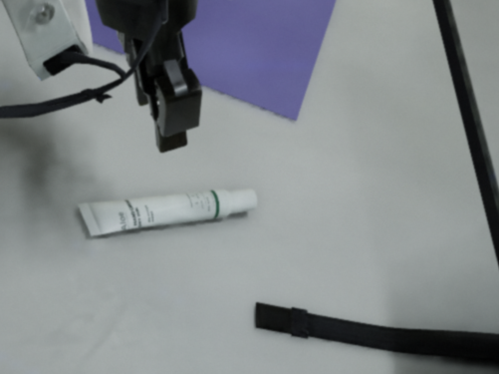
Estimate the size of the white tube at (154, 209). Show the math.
True span: about 10.8 cm
Edge pixels: (83, 220), (218, 200)
Span in the image = sqrt((218 - 83)^2 + (220 - 200)^2) = 136 px
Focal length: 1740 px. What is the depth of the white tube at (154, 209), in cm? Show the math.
Depth = focal length * true span / span in the image = 1740 * 10.8 / 136 = 138.2 cm
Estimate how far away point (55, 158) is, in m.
1.37
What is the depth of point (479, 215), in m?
1.49
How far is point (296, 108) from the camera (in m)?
1.50
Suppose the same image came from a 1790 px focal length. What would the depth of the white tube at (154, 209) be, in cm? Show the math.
Depth = focal length * true span / span in the image = 1790 * 10.8 / 136 = 142.1 cm
